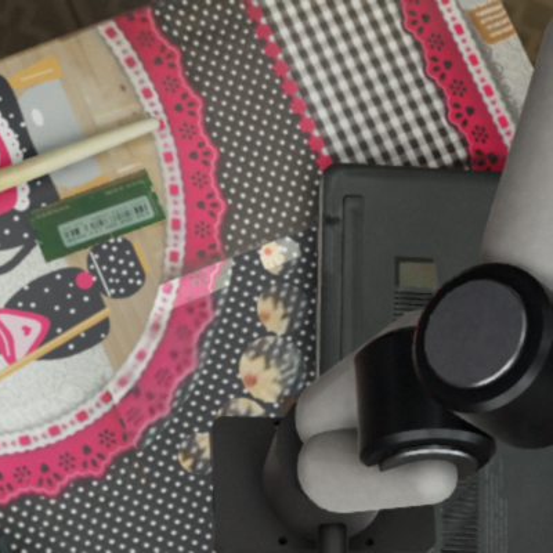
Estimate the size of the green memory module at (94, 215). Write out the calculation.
True span ≈ 6.9 cm
Opposite edges: (36, 238), (155, 193)
Span in pixels = √((155 - 36)² + (238 - 193)²) = 127 px
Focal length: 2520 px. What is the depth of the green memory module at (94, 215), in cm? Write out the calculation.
Distance from the camera = focal length × true span / span in pixels = 2520 × 6.9 / 127 = 136.9 cm
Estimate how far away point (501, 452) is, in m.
1.314
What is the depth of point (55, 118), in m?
1.371
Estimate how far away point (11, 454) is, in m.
1.326
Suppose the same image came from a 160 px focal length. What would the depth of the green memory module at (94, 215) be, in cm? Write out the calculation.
Distance from the camera = focal length × true span / span in pixels = 160 × 6.9 / 127 = 8.7 cm
